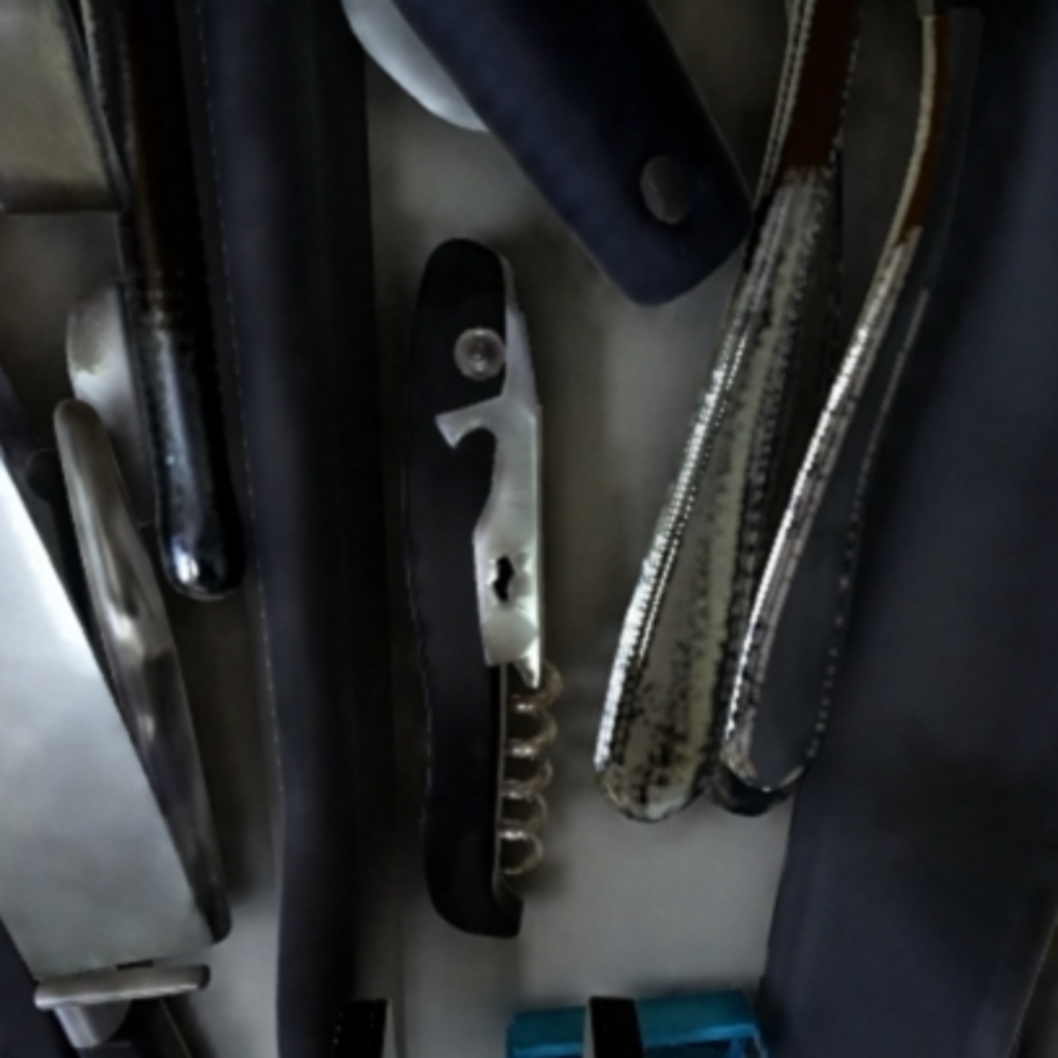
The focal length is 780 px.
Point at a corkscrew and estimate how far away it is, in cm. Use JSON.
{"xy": [483, 579], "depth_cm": 12.9}
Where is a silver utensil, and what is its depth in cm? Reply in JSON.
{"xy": [657, 781], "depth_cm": 14.6}
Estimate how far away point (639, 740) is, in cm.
14.1
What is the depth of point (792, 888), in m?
0.168
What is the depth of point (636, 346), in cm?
12.8
